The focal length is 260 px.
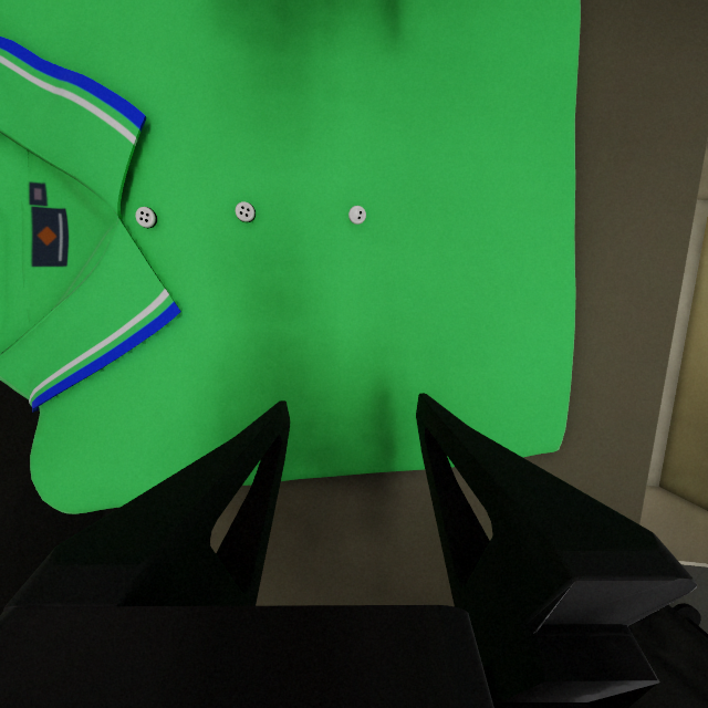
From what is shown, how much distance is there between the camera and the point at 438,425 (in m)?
0.087

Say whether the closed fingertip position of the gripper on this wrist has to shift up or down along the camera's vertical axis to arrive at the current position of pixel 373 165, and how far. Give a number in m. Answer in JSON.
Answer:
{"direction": "up", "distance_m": 0.134}

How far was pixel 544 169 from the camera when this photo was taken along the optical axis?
151mm

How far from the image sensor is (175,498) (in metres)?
0.056

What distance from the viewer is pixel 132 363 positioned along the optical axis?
0.497 feet

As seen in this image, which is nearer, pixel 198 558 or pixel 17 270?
pixel 198 558

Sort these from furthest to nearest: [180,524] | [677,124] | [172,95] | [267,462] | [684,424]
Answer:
1. [684,424]
2. [677,124]
3. [172,95]
4. [267,462]
5. [180,524]

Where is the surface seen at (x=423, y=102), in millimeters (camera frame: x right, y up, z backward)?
(40, 145, -148)

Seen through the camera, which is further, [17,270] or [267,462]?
[17,270]

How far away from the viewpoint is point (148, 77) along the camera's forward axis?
134 mm

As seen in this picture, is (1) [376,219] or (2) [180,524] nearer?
(2) [180,524]

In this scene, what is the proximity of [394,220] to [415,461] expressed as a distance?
5.80 inches

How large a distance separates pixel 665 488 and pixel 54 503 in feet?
2.058

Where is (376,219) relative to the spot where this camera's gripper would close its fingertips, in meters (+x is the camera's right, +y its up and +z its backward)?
(0.014, 0.104, -0.035)

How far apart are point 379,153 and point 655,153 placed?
0.562 ft

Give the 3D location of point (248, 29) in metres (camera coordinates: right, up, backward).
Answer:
(-0.058, 0.178, -0.141)

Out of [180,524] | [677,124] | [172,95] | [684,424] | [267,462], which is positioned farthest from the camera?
[684,424]

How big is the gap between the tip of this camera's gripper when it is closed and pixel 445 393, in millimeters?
68

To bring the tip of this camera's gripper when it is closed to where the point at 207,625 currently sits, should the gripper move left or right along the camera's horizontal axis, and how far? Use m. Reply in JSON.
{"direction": "left", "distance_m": 0.020}

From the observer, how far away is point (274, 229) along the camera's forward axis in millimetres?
148

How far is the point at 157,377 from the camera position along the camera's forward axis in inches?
5.99

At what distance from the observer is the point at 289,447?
16.0cm

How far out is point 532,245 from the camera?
0.153 m

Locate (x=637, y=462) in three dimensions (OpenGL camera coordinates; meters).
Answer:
(0.189, -0.073, -0.172)

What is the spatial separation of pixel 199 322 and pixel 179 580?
133mm

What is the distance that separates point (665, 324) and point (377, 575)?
0.254m

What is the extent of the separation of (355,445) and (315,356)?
60 mm
